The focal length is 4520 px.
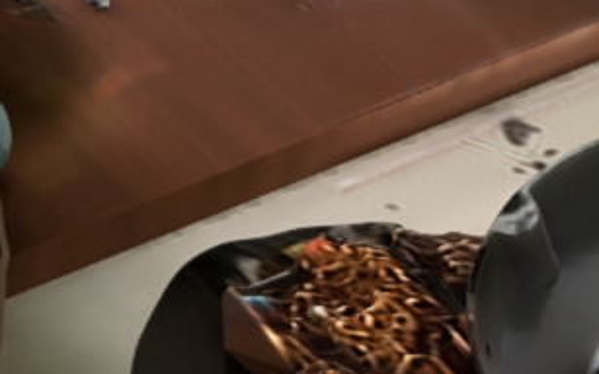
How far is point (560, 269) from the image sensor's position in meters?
1.474

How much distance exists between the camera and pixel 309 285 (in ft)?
4.733

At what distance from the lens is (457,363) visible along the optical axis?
1421mm

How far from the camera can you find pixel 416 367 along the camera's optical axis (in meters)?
1.413

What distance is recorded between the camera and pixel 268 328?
4.664ft

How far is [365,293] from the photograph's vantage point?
1.441 meters

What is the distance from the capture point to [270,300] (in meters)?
1.434

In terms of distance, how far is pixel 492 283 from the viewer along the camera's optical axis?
1.448 meters

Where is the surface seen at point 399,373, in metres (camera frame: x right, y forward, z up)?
(0.031, 1.410, -0.058)

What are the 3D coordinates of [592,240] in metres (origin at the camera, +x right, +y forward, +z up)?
(0.096, 1.477, -0.018)

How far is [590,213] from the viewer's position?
4.838ft
